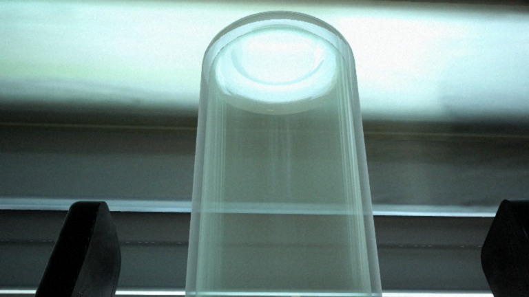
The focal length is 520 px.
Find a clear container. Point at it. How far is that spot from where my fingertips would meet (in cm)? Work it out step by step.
Where the fingertips would meet: at (299, 189), depth ≈ 12.9 cm
Clear container: at (250, 179), depth ≈ 10.7 cm
Ahead = object depth − fingertip depth = 10.7 − 12.9 = -2.2 cm
Right of the fingertips ≈ -1.2 cm
Down from the fingertips ≈ -0.4 cm
Total distance = √(ahead² + right² + down²) = √((-2.2)² + (-1.2)² + (-0.4)²) = 2.5 cm
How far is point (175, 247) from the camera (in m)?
0.179
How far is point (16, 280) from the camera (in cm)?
17.0
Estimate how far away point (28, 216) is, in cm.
18.2
